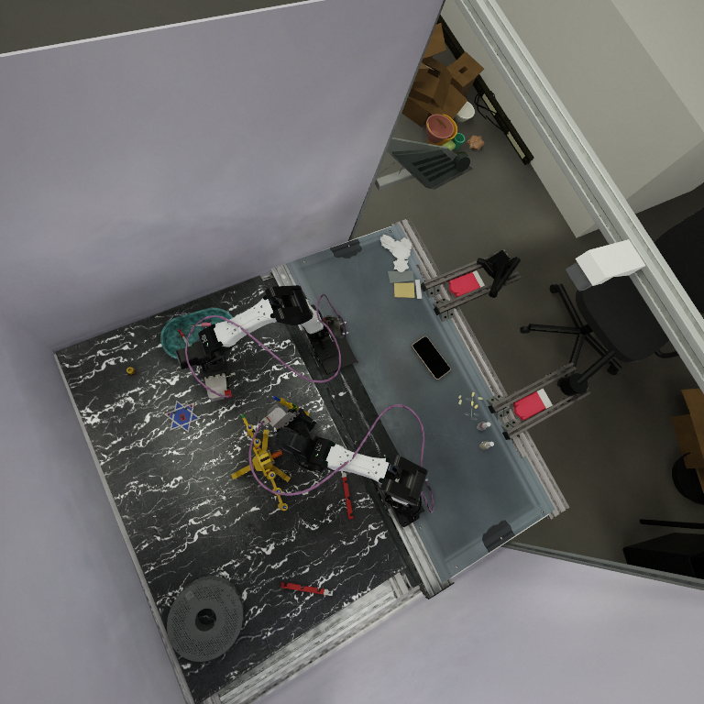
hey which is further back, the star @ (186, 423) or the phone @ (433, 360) the phone
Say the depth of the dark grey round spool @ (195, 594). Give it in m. roughly 1.28 m
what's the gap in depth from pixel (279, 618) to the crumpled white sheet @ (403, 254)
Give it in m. roughly 0.43 m
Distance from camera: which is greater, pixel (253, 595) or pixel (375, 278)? pixel (375, 278)
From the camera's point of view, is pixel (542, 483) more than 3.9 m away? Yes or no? no
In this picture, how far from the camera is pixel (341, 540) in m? roughly 1.46 m
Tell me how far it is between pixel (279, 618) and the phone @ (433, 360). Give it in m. roughly 0.97 m
